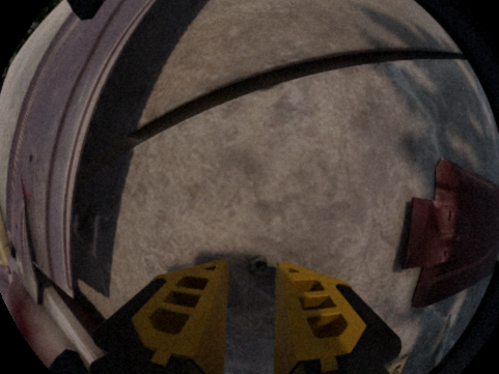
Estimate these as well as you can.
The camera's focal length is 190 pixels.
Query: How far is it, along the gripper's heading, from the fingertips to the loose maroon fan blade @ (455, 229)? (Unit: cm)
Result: 0.9 cm
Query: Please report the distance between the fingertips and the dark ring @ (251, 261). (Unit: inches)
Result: 0.3 in
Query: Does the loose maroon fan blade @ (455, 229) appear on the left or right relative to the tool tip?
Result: right
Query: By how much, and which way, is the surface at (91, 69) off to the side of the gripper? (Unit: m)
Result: left by 0.081 m
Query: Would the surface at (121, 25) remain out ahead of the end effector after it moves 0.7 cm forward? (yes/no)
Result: yes
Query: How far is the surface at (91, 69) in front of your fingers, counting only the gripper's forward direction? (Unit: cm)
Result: 0.7 cm
